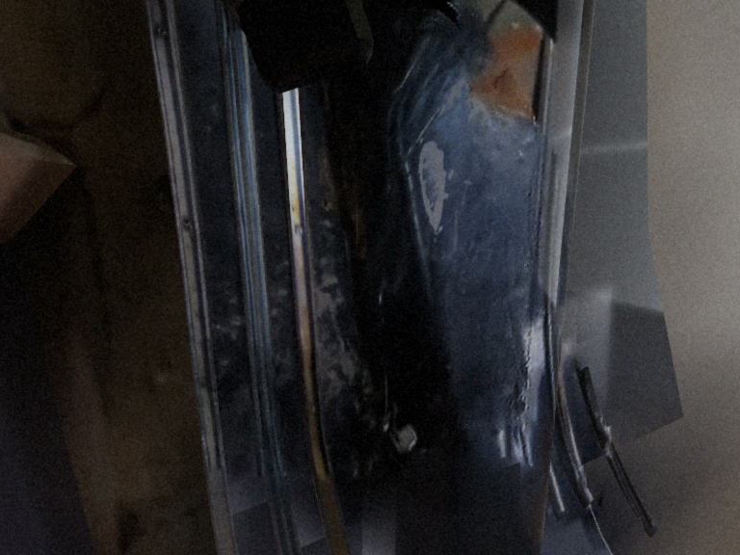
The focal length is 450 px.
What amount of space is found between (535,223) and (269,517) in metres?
0.367

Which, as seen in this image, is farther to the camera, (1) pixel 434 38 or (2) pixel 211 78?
(2) pixel 211 78

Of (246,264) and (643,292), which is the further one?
(643,292)

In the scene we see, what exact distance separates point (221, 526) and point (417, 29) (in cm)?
44.1

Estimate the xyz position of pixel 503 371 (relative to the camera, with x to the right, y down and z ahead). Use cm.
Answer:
(11.4, 8.0, 37.8)

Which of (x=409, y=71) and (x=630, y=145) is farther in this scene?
(x=630, y=145)

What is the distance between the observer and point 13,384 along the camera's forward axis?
1.487 ft

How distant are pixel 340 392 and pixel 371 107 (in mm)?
267

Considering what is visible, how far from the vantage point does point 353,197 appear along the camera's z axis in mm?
414

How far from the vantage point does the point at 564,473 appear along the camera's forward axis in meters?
0.607

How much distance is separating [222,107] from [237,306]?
0.526 feet

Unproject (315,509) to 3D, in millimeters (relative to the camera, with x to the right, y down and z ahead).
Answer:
(-54, 233, 458)

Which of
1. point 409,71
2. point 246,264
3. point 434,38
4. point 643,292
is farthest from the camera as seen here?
point 643,292

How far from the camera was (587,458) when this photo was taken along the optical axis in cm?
62.2

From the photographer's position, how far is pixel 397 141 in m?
0.373

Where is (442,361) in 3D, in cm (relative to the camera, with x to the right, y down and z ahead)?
(6.1, 7.0, 37.1)

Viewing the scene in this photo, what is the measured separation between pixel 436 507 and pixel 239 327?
9.28 inches

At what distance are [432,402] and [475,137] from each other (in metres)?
0.218

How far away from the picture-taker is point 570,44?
1.122 feet

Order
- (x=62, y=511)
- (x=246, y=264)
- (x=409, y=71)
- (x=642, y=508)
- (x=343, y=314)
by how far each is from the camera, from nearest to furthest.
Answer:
(x=409, y=71) → (x=246, y=264) → (x=343, y=314) → (x=62, y=511) → (x=642, y=508)

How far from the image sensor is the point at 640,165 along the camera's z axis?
0.560m

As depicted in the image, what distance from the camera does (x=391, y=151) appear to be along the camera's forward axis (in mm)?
381

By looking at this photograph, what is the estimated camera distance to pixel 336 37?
0.739ft
